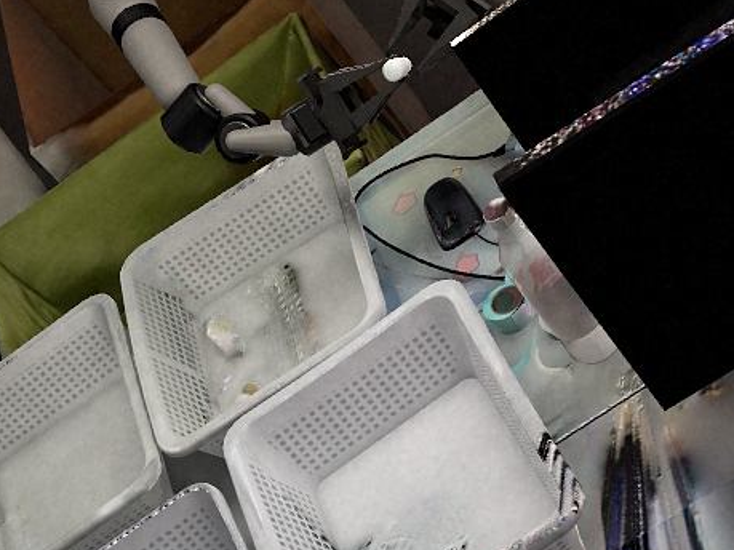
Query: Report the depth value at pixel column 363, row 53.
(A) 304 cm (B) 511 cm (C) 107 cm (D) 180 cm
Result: A
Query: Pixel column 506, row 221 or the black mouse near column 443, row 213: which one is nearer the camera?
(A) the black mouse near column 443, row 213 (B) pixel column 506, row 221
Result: B
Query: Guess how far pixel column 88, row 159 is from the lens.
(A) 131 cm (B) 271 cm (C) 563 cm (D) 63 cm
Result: B
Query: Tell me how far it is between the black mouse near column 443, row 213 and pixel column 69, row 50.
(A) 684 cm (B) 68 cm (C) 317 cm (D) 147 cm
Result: D
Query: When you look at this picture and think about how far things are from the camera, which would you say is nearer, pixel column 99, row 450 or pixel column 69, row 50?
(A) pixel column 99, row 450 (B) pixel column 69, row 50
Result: A
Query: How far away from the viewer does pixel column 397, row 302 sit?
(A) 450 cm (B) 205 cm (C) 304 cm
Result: B
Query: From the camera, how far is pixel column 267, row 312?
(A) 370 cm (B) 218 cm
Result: B
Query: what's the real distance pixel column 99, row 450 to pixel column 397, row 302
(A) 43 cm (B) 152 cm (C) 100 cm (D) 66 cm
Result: A
